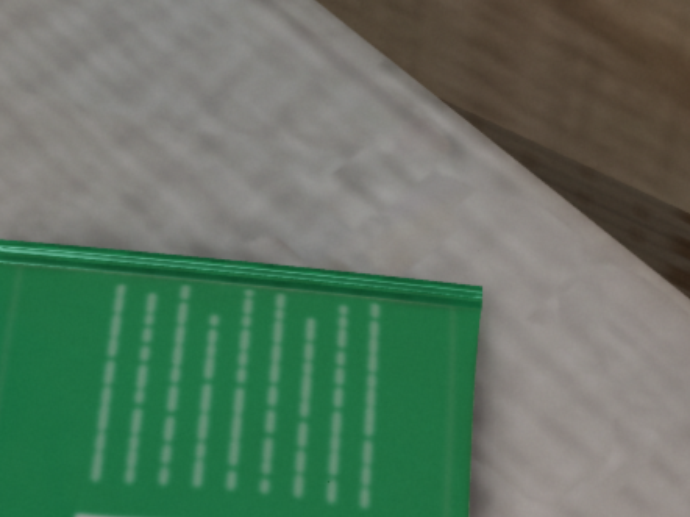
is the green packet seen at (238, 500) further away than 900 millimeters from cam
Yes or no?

no

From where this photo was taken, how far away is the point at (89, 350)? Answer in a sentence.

From the lens, the point at (89, 350) is about 462 millimeters away.

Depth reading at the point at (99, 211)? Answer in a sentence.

From the lens, the point at (99, 211) is about 494 millimeters away.

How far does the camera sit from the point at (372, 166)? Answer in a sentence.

The scene depth at the point at (372, 166) is 501 millimeters.

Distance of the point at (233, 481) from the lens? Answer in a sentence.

Relative to the camera, the point at (233, 481) sits at a depth of 447 millimeters.

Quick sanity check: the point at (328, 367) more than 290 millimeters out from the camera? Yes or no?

yes

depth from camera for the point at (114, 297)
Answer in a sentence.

From where the picture was taken, the point at (114, 297) is about 471 millimeters away.

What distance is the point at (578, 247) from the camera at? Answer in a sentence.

The scene depth at the point at (578, 247) is 492 millimeters.

